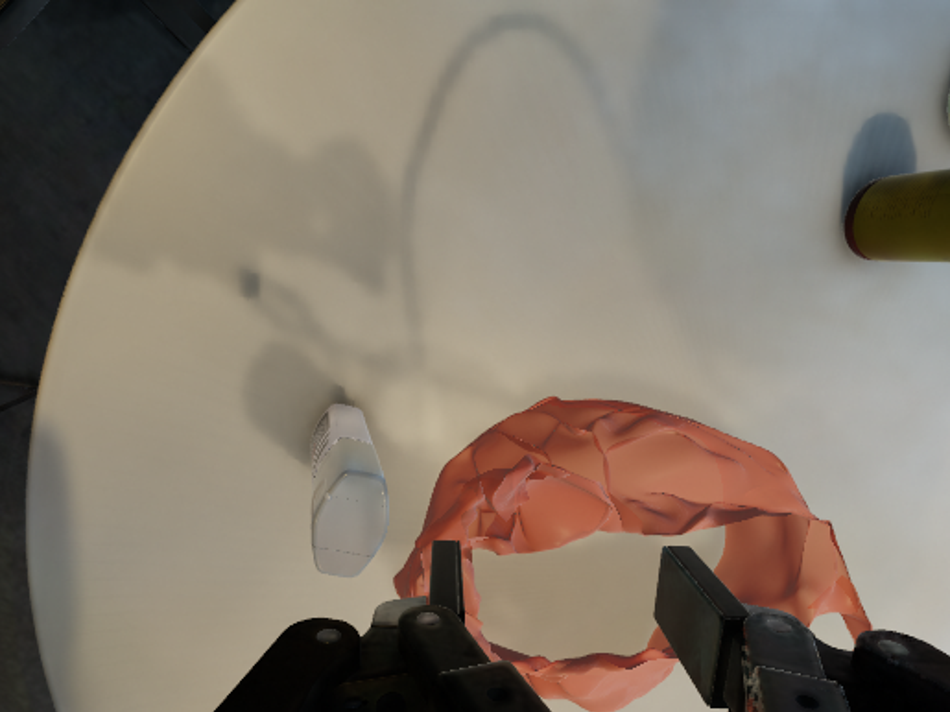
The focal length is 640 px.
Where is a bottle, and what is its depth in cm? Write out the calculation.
Position in the image: (941, 205)
Endpoints: (939, 169), (939, 261)
Size in the image = 261 - 169 = 92 px
Actual size ≈ 4.8 cm
Depth = focal length · actual size / size in the image = 640 · 4.8 / 92 = 33.4 cm
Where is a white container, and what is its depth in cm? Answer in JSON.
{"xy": [349, 425], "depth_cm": 31.1}
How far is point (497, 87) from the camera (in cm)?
32.8
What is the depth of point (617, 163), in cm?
35.1
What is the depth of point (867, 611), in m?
0.486
